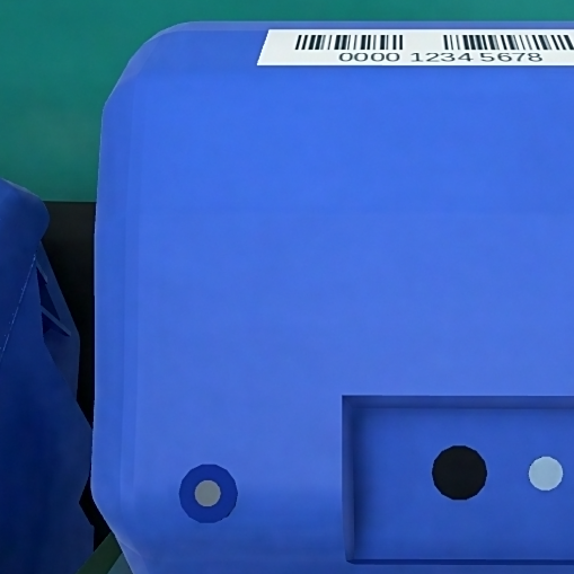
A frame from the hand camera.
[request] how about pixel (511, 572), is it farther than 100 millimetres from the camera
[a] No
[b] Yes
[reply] a
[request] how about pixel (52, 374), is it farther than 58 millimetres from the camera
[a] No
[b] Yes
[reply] b
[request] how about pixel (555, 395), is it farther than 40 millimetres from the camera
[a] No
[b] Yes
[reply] b
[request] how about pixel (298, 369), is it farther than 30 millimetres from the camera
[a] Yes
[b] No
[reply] a
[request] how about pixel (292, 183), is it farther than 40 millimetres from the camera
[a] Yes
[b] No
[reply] a
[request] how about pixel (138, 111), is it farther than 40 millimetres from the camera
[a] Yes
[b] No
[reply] a
